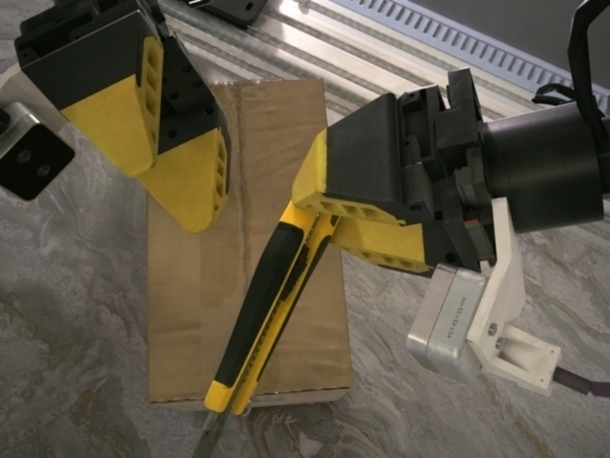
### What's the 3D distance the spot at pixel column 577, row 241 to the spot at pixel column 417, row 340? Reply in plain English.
They're about 42.0 centimeters apart.

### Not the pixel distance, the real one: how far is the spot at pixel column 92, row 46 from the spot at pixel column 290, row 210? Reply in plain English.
Close to 12.2 centimeters.

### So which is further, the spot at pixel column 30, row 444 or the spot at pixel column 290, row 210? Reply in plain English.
The spot at pixel column 30, row 444, by depth.

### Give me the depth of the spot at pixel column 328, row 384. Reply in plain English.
Approximately 41.1 centimeters.

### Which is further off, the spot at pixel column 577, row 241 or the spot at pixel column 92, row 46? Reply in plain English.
Farther: the spot at pixel column 577, row 241

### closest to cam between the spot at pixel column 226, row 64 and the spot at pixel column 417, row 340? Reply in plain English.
The spot at pixel column 417, row 340, it seems.

